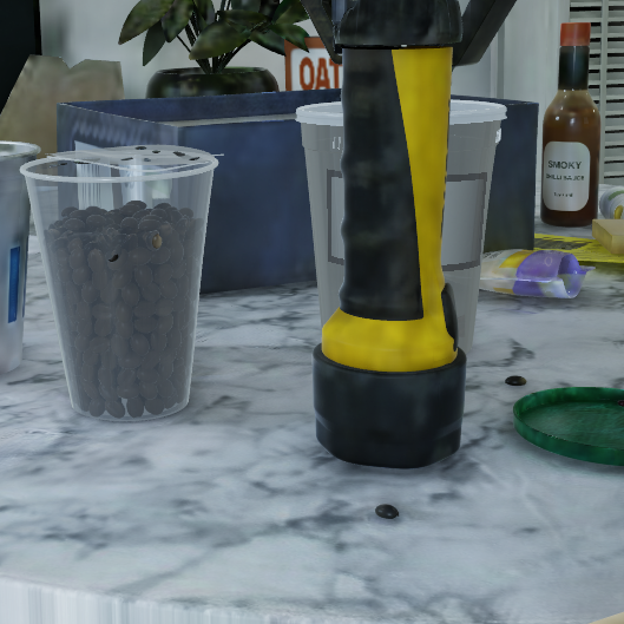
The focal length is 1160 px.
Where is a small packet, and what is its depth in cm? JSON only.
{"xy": [565, 268], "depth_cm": 78.0}
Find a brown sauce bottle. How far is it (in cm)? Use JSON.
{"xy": [578, 155], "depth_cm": 100.9}
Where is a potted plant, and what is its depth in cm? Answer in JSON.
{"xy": [212, 41], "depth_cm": 147.7}
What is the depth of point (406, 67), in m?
0.468
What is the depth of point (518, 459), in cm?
50.3
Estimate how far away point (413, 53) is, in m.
0.467
